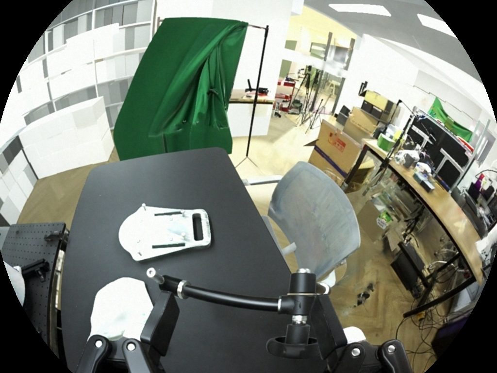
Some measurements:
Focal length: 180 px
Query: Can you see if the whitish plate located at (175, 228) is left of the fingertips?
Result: Yes.
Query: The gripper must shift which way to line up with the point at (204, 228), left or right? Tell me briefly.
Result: Easy: left.
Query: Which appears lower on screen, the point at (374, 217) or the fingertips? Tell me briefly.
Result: In the image, the fingertips appear lower than the point at (374, 217).
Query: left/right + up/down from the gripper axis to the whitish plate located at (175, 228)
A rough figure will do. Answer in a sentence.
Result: To line the gripper up with the whitish plate located at (175, 228) in its own frame, it should move 8 inches to the left and 6 inches down.
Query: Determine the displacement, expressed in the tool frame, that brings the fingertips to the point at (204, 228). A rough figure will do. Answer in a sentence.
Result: In the gripper frame, the offset from the fingertips to the point at (204, 228) is 5 inches to the left, 6 inches down and 14 inches forward.
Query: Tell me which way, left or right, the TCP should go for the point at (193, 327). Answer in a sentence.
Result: For the point at (193, 327), it's left.
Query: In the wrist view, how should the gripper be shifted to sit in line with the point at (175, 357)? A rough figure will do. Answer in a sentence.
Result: Move 6 inches to the left and 13 inches down to align with the point at (175, 357).
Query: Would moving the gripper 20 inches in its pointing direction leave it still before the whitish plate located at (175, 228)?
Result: No.
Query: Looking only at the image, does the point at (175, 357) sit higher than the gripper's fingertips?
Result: No.
